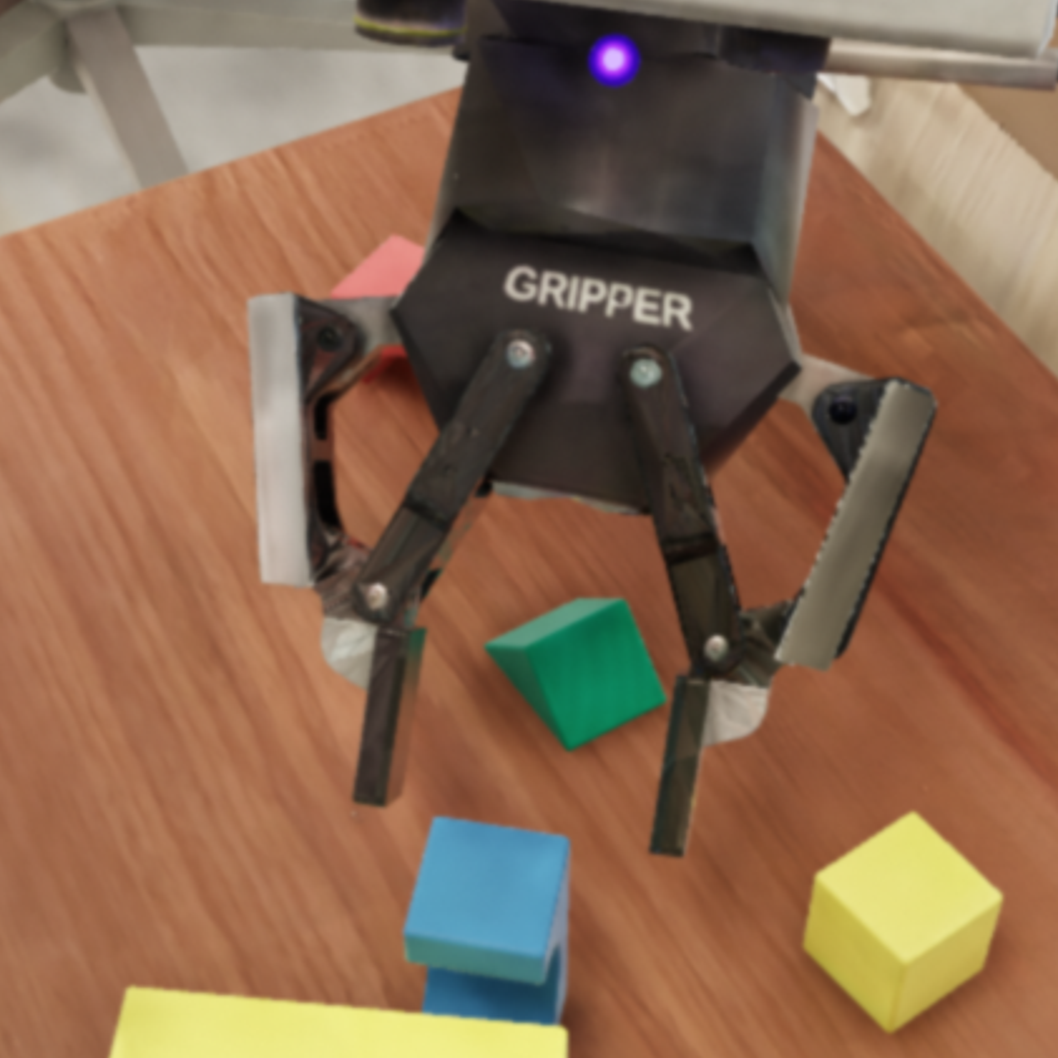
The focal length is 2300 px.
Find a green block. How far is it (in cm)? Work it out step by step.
Position in the image: (594, 654)
Edge pixels: (525, 698), (642, 639)
Size in pixels = √((642 − 525)² + (698 − 639)²) = 131 px
True size ≈ 3.2 cm
Distance = focal length × true size ÷ size in pixels = 2300 × 3.2 ÷ 131 = 56.2 cm
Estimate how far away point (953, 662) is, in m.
0.571
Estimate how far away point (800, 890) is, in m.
0.529
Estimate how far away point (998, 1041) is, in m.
0.503
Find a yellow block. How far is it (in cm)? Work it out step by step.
Position in the image: (865, 936)
Edge pixels: (838, 982), (962, 858)
Size in pixels = √((962 − 838)² + (982 − 858)²) = 175 px
True size ≈ 4.0 cm
Distance = focal length × true size ÷ size in pixels = 2300 × 4.0 ÷ 175 = 52.6 cm
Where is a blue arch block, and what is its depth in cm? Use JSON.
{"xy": [478, 953], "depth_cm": 45.3}
